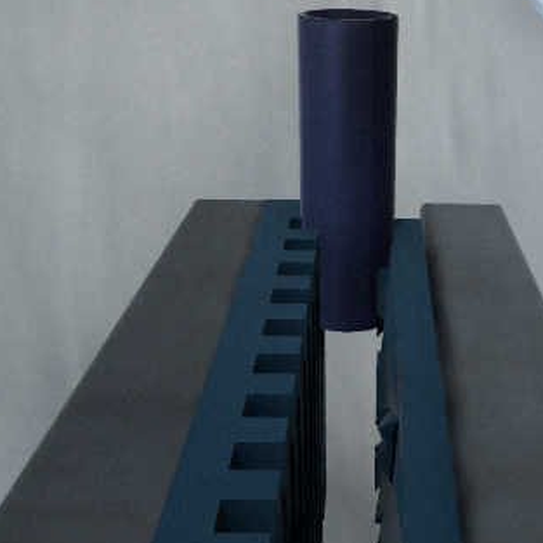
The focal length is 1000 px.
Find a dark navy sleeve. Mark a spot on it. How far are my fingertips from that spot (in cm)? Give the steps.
Where the fingertips would meet: pixel (348, 354), depth ≈ 7.5 cm
Dark navy sleeve: pixel (353, 54), depth ≈ 6.0 cm
Forward = object depth − fingertip depth = 6.0 − 7.5 = -1.5 cm
Right of the fingertips ≈ 0.1 cm
Down from the fingertips ≈ -1.9 cm
Straight-line distance = √(forward² + right² + down²) = √((-1.5)² + 0.1² + (-1.9)²) = 2.4 cm
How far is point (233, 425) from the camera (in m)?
0.042
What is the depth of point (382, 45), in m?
0.060
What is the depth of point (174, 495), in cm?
3.7
